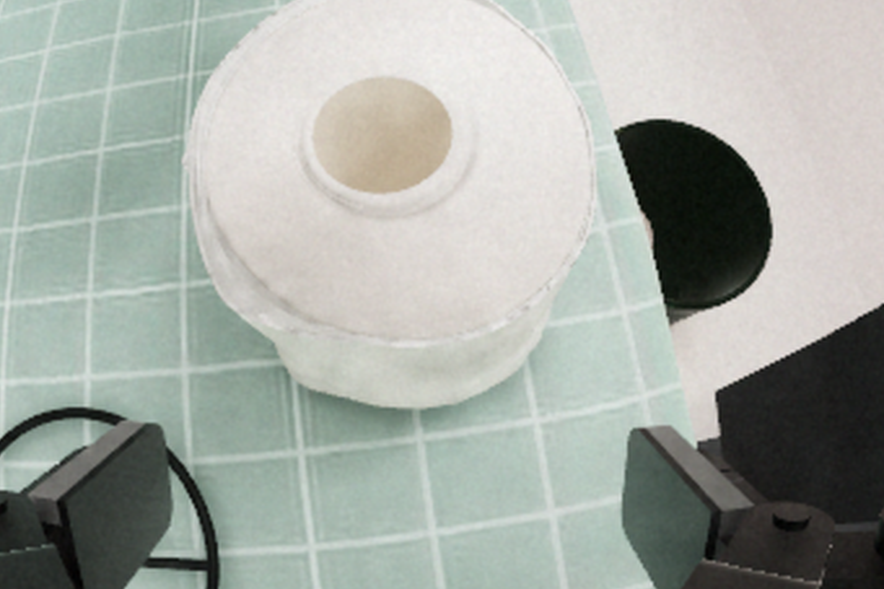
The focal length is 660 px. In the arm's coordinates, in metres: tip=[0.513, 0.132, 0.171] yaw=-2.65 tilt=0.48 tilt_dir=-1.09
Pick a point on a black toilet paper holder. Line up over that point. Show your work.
Black toilet paper holder: pixel (185, 476)
Going straight down, the gripper lands at: (407, 489)
Gap right in the image ≈ -0.088 m
Gap up in the image ≈ 0.001 m
Image right, in the arm's axes = (cos(yaw), sin(yaw)) = (cos(-2.65), sin(-2.65)) = (-0.882, -0.472)
Image up, in the arm's axes = (-sin(yaw), cos(yaw)) = (0.472, -0.882)
Move = gap right × image right + gap up × image up = -0.088 × (-0.882, -0.472) + 0.001 × (0.472, -0.882) = (0.078, 0.041) m
Target = tip + move = (0.513, 0.132) + (0.078, 0.041) = (0.591, 0.173) m
Length of the move = √(0.078² + 0.041²) = 0.088 m
Already lined up (within 0.02 m)? 0.088 ≥ 0.02, so no
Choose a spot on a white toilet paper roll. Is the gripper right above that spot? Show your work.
White toilet paper roll: pixel (377, 219)
Going straight down, the gripper lands at: (407, 489)
Gap right in the image ≈ -0.007 m
Gap up in the image ≈ 0.068 m
Image right, in the arm's axes = (cos(yaw), sin(yaw)) = (cos(-2.65), sin(-2.65)) = (-0.882, -0.472)
Image up, in the arm's axes = (-sin(yaw), cos(yaw)) = (0.472, -0.882)
Move = gap right × image right + gap up × image up = -0.007 × (-0.882, -0.472) + 0.068 × (0.472, -0.882) = (0.038, -0.057) m
Target = tip + move = (0.513, 0.132) + (0.038, -0.057) = (0.551, 0.075) m
Length of the move = √(0.038² + (-0.057)²) = 0.069 m
Lined up (within 0.02 m)? 0.069 ≥ 0.02, so no
